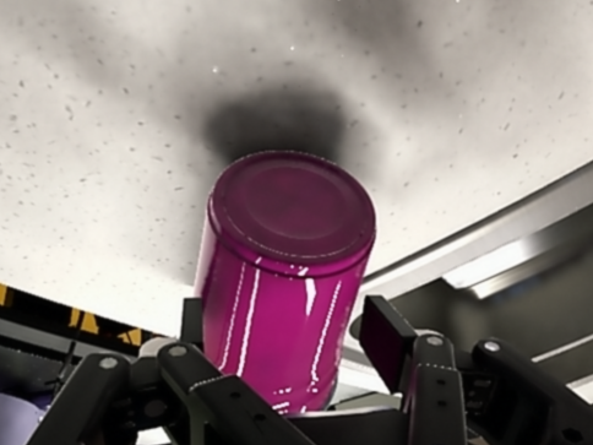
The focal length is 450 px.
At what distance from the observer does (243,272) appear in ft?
0.458

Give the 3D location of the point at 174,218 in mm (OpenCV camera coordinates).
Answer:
(-55, -2, 199)

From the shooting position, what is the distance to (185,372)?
0.103 metres

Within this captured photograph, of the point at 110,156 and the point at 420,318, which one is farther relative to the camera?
the point at 420,318

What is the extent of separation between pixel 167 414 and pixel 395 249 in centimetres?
16.7

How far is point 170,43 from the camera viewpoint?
0.417ft

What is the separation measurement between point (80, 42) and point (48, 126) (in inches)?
1.55

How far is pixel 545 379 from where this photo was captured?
0.356 feet

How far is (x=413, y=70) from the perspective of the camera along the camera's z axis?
149 mm

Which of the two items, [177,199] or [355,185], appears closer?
[355,185]

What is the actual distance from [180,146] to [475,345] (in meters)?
0.123

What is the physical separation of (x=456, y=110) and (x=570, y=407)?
113 millimetres

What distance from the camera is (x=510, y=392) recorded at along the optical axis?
0.401 ft

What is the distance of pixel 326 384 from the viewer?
0.199 meters

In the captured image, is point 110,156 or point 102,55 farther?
point 110,156

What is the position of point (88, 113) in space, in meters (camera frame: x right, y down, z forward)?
(-0.070, -0.040, 0.142)

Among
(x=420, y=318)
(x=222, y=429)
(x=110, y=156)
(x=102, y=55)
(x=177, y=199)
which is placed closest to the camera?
(x=222, y=429)

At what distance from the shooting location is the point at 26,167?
0.156 metres

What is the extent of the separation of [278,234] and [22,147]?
10.3cm

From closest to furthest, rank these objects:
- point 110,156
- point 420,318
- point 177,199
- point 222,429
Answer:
1. point 222,429
2. point 110,156
3. point 177,199
4. point 420,318

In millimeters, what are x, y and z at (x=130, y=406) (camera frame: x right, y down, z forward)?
(-41, 47, 102)

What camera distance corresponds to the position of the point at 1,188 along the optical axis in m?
0.162

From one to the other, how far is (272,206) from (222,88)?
0.141 ft
